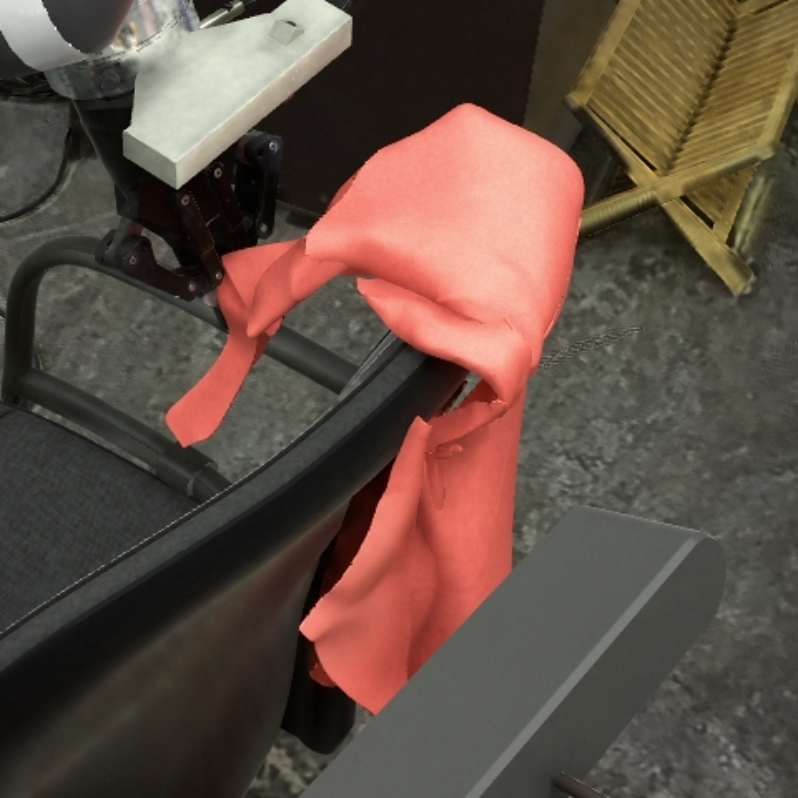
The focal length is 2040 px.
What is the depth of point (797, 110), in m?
2.919
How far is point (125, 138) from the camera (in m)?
1.022
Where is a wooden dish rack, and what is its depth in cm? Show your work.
Pixel: (684, 130)
Edges: (578, 77), (777, 145)
Size in pixels = sqrt((777 - 578)^2 + (145 - 77)^2) = 210 px
Physical size: about 26.6 cm
Depth = focal length * physical size / size in pixels = 2040 * 26.6 / 210 = 258.4 cm
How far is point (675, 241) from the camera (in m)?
2.675
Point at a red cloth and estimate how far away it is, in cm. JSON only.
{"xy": [466, 188], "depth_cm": 108.4}
